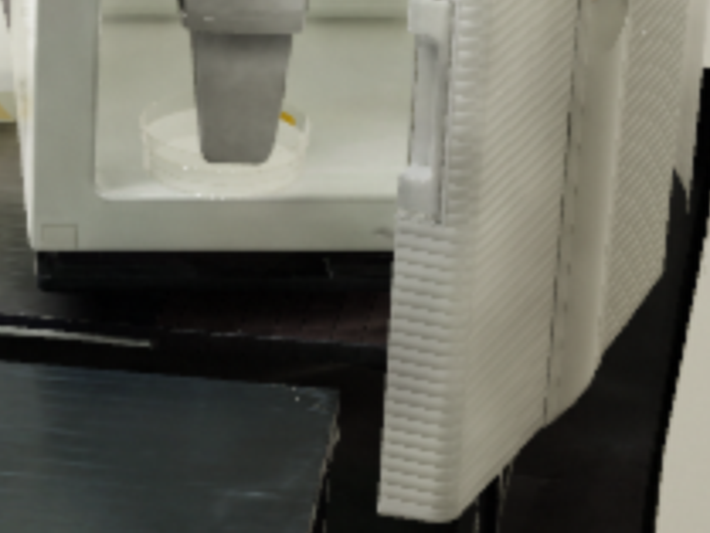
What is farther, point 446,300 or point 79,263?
point 79,263

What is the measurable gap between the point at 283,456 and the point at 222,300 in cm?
17.7

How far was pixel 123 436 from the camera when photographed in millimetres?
2090

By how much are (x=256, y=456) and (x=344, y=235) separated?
17.0 cm

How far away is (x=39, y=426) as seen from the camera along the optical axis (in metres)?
2.096

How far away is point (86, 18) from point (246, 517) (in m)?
0.295

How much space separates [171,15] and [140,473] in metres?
0.436

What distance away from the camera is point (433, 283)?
1864 millimetres

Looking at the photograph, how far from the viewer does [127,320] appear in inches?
86.70

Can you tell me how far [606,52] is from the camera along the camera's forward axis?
1.962 meters

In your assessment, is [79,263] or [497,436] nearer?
[497,436]

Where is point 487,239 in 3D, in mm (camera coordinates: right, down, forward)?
(63, -13, 1870)

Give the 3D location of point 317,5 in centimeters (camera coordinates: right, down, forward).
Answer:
(-2.3, -16.1, 241.0)

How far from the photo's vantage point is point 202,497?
6.670 ft

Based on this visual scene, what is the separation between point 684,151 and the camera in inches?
110.37

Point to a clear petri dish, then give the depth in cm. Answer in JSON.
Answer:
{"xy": [259, 188], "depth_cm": 216.6}

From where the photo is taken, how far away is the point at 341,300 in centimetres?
223.6
